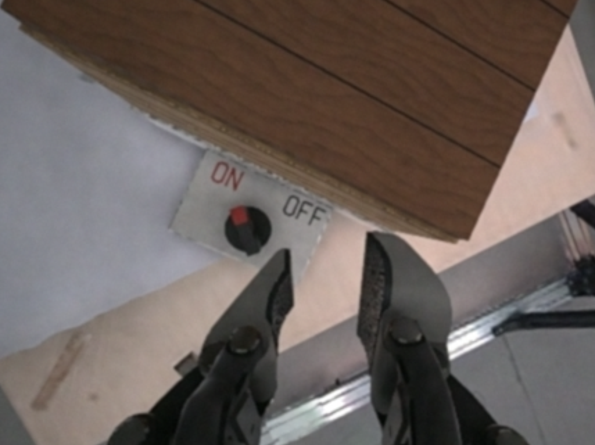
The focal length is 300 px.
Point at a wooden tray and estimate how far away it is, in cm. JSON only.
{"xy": [211, 124], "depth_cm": 11.6}
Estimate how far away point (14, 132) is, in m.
0.216
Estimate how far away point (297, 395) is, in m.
0.916
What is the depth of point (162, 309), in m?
0.255
